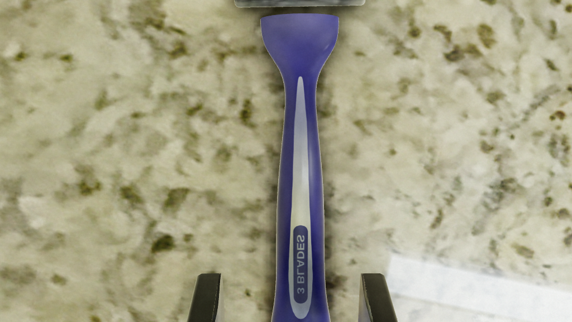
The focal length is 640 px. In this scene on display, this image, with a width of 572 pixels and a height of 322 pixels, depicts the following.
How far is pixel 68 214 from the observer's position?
0.664ft

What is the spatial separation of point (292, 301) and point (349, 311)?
2.5 cm

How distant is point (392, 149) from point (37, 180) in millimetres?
112

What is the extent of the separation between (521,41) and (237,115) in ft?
0.294

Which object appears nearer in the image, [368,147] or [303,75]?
[303,75]

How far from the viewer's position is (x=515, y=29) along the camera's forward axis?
195mm

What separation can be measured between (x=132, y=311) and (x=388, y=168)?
9.4 cm

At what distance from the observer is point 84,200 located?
20.2 centimetres

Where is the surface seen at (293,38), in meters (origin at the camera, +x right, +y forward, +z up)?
(0.002, 0.178, 0.034)

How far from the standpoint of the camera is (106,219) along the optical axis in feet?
0.664

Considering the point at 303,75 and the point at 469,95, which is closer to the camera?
the point at 303,75

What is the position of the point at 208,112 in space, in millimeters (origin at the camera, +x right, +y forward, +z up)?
(-24, 198, 15)

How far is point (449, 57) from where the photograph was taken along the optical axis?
19.6cm

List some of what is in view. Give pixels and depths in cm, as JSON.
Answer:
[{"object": "blue razor", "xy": [302, 197], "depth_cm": 18.0}]

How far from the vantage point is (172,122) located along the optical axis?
198 mm

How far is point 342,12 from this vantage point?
0.194 meters

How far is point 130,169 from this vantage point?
0.200 meters
